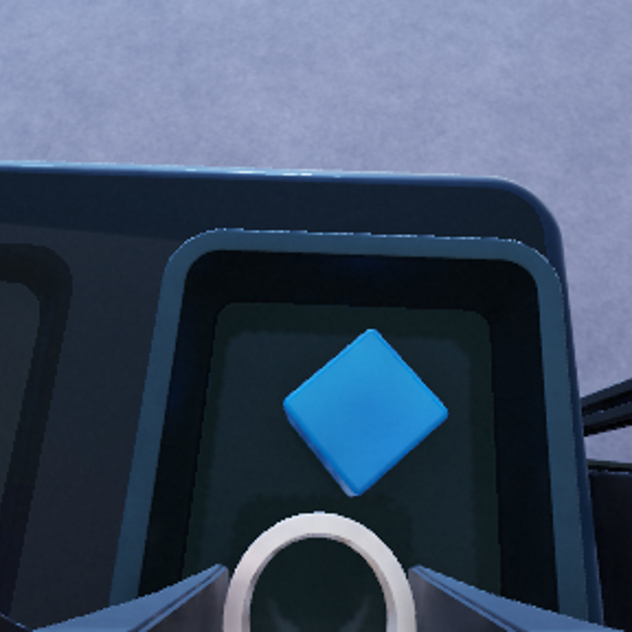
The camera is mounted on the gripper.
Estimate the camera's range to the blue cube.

Estimated at 13.4 centimetres.

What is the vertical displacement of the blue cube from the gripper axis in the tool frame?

3.0 centimetres up relative to the gripper axis.

